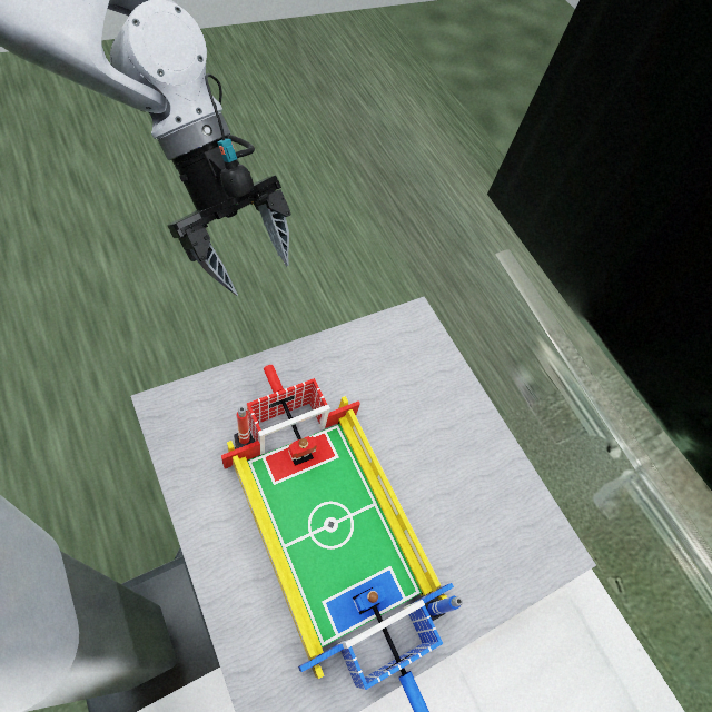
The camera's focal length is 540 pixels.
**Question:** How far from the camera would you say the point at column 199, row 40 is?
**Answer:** 53.6 centimetres

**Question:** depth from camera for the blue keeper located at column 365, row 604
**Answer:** 57.8 centimetres

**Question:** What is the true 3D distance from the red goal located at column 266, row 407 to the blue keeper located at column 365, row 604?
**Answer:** 25.9 centimetres

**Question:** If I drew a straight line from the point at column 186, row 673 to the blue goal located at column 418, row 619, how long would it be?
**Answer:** 69.7 centimetres

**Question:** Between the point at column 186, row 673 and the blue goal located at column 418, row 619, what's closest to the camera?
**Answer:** the blue goal located at column 418, row 619

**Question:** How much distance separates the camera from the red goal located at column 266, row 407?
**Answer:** 68.2 centimetres

